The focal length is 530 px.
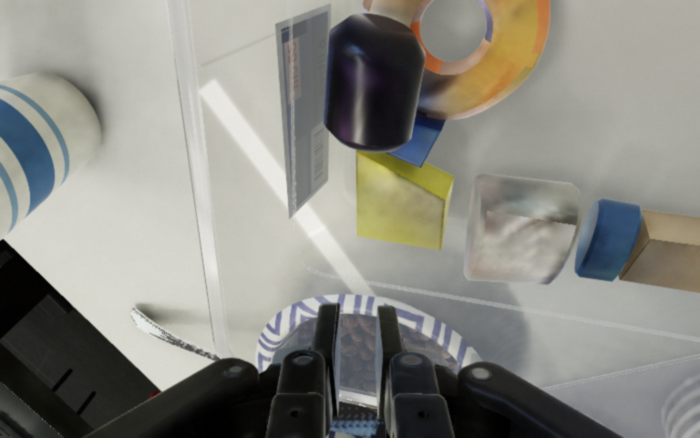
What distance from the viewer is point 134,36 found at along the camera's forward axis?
28.4 cm

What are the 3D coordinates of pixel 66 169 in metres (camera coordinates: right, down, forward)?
(-0.157, -0.028, 0.294)

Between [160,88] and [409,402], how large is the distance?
0.796ft

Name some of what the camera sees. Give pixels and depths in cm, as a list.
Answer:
- blue cylinder (603, 238): 24.4 cm

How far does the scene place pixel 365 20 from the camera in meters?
0.209

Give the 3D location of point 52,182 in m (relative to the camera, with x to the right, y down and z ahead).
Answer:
(-0.159, -0.019, 0.284)

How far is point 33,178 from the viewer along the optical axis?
10.43 inches

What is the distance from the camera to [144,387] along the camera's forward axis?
193.7cm

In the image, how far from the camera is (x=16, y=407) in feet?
1.733

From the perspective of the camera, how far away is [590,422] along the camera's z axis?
0.386 feet

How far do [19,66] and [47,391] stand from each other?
37.1cm

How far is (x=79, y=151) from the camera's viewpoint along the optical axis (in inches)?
11.86

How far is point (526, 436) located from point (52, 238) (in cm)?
35.8

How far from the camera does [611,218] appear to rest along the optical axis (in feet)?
0.804

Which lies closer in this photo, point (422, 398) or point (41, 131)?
point (422, 398)

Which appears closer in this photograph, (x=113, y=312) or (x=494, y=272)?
(x=494, y=272)

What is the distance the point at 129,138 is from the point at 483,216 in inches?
8.39

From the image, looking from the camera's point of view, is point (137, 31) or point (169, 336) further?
point (169, 336)
